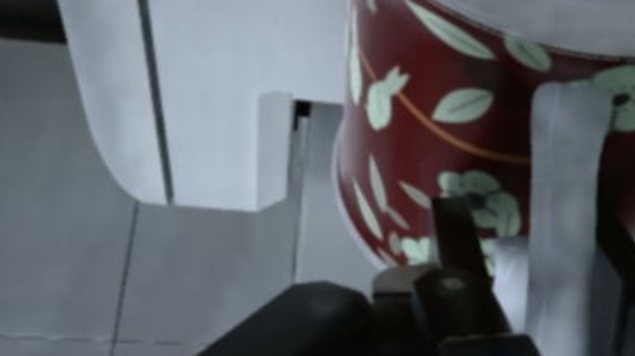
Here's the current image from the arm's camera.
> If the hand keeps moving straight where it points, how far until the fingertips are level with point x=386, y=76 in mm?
5
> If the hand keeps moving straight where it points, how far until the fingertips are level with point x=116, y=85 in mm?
113
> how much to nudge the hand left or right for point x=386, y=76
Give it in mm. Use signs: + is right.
-26
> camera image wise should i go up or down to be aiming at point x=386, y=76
up
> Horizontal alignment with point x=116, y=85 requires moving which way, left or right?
left
